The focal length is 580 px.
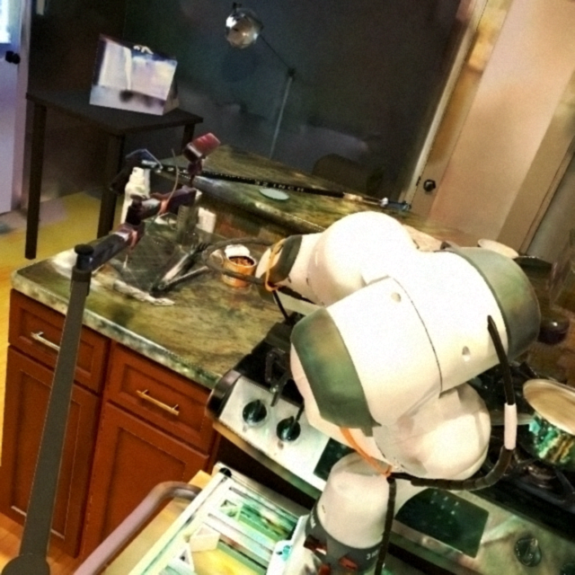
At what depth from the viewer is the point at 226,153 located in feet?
6.630

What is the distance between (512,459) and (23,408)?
1.168 metres

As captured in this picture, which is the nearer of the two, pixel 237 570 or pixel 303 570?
pixel 303 570

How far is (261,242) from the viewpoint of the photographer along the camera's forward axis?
93.8cm

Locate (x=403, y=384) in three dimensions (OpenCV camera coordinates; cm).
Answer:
(9.3, 7.7, 46.5)

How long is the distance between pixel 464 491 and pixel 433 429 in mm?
627

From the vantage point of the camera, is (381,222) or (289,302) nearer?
(381,222)

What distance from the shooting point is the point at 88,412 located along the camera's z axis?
1.375 meters

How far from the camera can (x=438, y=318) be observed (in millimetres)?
461

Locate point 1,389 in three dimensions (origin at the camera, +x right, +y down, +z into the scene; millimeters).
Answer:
(-1115, 397, 2259)

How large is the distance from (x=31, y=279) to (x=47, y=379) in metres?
0.257

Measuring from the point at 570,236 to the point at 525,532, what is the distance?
3.308ft

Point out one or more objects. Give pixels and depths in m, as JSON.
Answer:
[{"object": "grate", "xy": [562, 502], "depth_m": 1.056}, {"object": "stove knob", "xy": [284, 430], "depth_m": 1.083}]

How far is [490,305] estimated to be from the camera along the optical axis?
0.467 meters

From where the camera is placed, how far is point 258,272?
882mm

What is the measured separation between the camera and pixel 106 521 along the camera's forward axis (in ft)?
4.912

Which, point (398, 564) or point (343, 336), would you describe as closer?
point (343, 336)

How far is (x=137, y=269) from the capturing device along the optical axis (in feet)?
4.738
